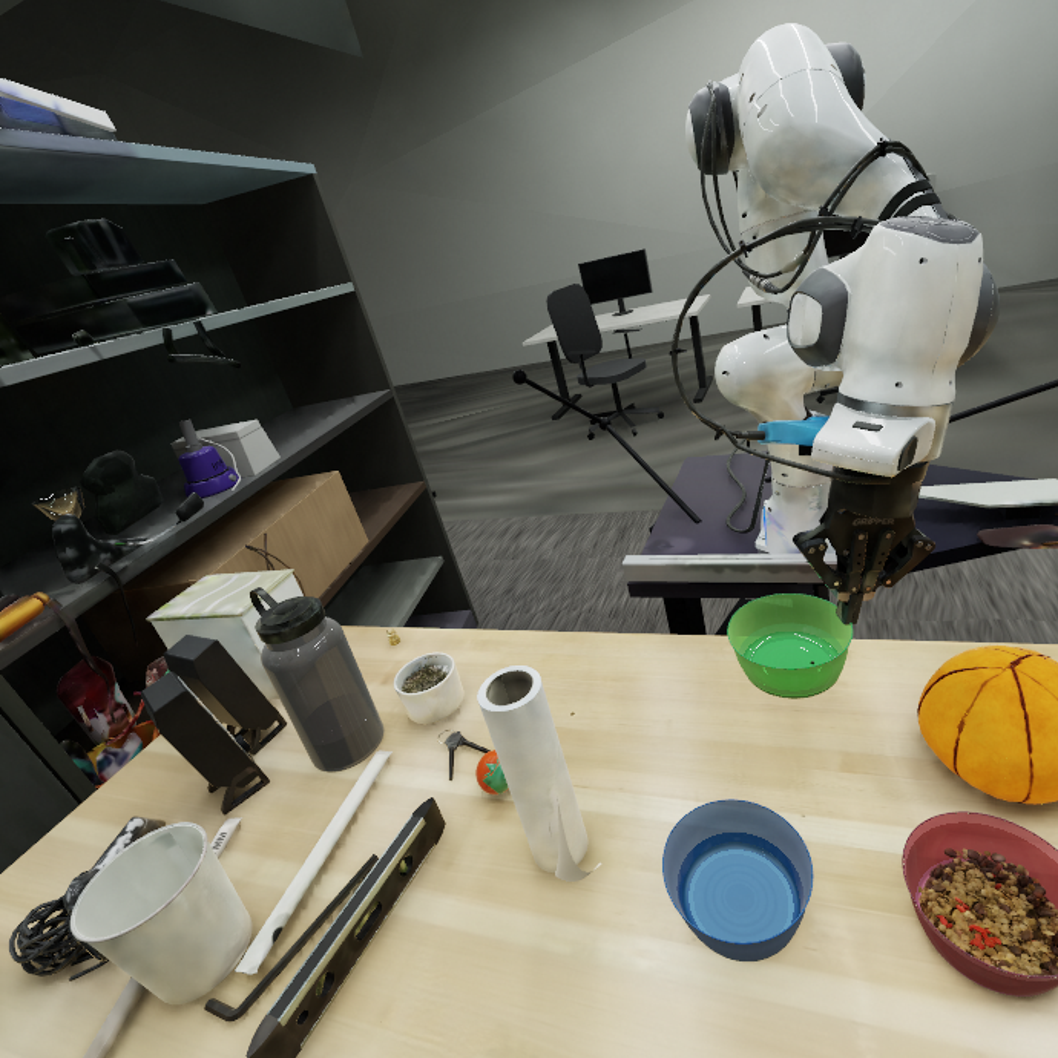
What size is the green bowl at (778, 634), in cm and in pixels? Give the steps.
Physical size ≈ 11.4 cm
Edge pixels: (731, 646), (849, 646)
Size in pixels = 849 − 731 = 118 px
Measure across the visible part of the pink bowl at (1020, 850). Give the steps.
Physical size ≈ 12.0 cm
Edge pixels: (941, 955), (1051, 844)
Size in pixels = √((1051 − 941)² + (955 − 844)²) = 156 px
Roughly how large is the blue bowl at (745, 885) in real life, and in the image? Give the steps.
Physical size ≈ 11.8 cm
Edge pixels: (688, 926), (791, 824)
Size in pixels = √((791 − 688)² + (926 − 824)²) = 145 px
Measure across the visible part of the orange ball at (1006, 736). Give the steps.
Physical size ≈ 13.1 cm
Edge pixels: (977, 787), (1052, 659)
Size in pixels = √((1052 − 977)² + (787 − 659)²) = 148 px
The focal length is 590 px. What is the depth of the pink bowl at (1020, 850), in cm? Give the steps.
Distance = focal length × physical size / size in pixels = 590 × 12.0 / 156 = 45.4 cm
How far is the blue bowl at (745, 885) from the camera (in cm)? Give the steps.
Distance = focal length × physical size / size in pixels = 590 × 11.8 / 145 = 48.0 cm
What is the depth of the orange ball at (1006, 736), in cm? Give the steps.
Distance = focal length × physical size / size in pixels = 590 × 13.1 / 148 = 52.2 cm
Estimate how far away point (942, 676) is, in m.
0.55
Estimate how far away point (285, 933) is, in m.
0.56
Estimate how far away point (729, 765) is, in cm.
62.1
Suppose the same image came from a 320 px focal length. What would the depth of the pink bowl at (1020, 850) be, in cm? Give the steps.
Distance = focal length × physical size / size in pixels = 320 × 12.0 / 156 = 24.6 cm
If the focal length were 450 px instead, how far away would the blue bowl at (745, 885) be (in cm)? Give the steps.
Distance = focal length × physical size / size in pixels = 450 × 11.8 / 145 = 36.6 cm
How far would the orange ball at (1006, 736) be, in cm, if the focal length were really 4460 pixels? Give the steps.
Distance = focal length × physical size / size in pixels = 4460 × 13.1 / 148 = 394.8 cm
